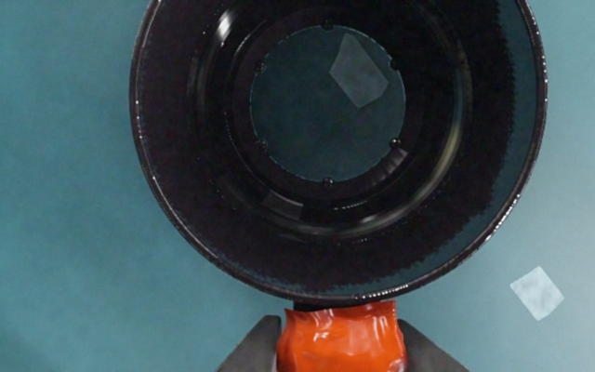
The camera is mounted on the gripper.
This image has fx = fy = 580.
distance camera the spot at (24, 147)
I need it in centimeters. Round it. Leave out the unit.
18
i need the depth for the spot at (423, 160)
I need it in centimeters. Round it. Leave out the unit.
14
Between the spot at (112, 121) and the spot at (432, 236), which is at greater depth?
spot at (112, 121)
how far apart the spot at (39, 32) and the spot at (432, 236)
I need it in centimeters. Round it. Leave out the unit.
13
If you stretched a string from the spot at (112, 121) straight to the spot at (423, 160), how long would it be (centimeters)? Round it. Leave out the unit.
9
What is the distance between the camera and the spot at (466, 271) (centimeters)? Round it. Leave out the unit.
18
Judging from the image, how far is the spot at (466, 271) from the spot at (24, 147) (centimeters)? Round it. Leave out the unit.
14
